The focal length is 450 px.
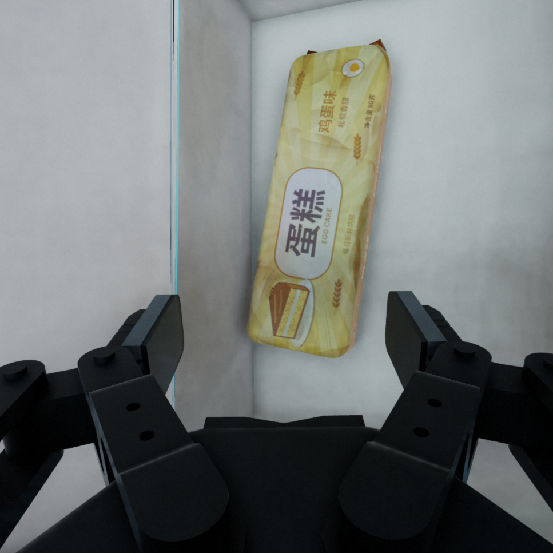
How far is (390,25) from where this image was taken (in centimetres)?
28.4

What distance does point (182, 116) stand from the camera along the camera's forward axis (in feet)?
0.71

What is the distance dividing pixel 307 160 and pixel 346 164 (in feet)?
0.07

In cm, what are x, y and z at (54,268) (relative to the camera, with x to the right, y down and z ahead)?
(-8.8, -0.3, 17.9)

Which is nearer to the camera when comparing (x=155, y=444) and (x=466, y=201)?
(x=155, y=444)

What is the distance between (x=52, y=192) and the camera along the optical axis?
18.1 centimetres

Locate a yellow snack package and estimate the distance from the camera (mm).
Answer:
[328, 266], 252 mm

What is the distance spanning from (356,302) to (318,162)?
0.08 meters

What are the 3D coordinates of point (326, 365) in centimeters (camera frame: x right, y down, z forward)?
(3.1, 5.6, 28.4)

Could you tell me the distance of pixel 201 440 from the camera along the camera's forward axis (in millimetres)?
82

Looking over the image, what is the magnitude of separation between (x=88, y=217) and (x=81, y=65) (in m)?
0.06

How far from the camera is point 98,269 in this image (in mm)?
189

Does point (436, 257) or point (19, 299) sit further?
point (436, 257)

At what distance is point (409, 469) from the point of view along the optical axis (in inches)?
2.50

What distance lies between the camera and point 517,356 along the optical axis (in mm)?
255

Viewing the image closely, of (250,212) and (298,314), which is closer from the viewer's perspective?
(298,314)

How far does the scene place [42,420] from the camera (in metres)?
0.10

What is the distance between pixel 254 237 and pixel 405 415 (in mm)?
232
